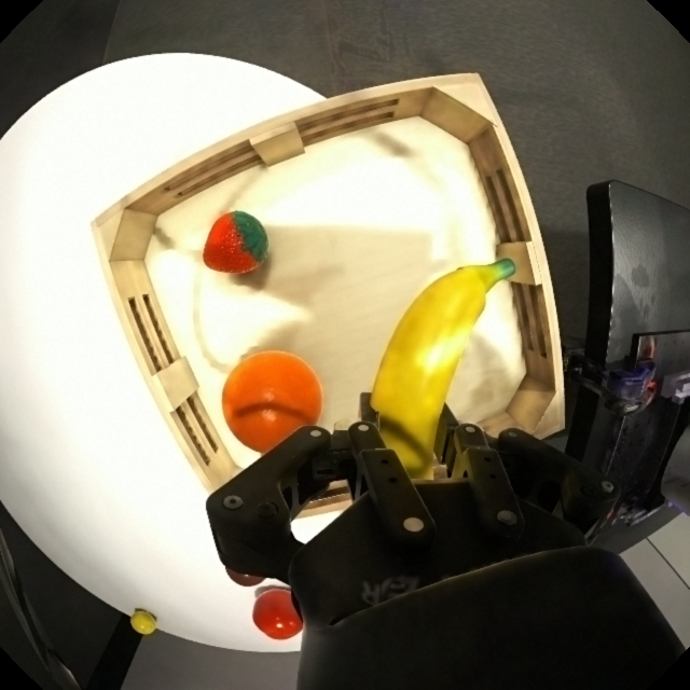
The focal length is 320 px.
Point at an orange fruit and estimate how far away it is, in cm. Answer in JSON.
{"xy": [273, 377], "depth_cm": 18.8}
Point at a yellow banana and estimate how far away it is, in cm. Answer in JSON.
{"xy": [458, 303], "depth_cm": 12.7}
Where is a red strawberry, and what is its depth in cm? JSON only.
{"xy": [243, 236], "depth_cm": 18.7}
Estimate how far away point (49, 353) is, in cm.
25.1
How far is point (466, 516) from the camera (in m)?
0.07
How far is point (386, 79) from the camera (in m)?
0.79
